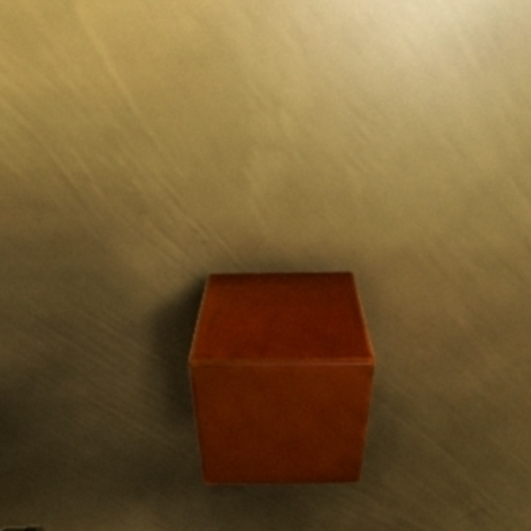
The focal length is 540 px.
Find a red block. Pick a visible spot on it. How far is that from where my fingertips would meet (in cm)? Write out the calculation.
Where the fingertips would meet: at (293, 496), depth ≈ 10.7 cm
Red block: at (298, 378), depth ≈ 11.3 cm
Forward = object depth - fingertip depth = 11.3 - 10.7 = 0.6 cm
Right of the fingertips ≈ 0.1 cm
Down from the fingertips ≈ -2.3 cm
Distance = √(forward² + right² + down²) = √(0.6² + 0.1² + (-2.3)²) = 2.4 cm
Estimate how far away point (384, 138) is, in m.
0.125
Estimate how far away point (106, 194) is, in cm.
13.2
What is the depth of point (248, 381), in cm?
11.3
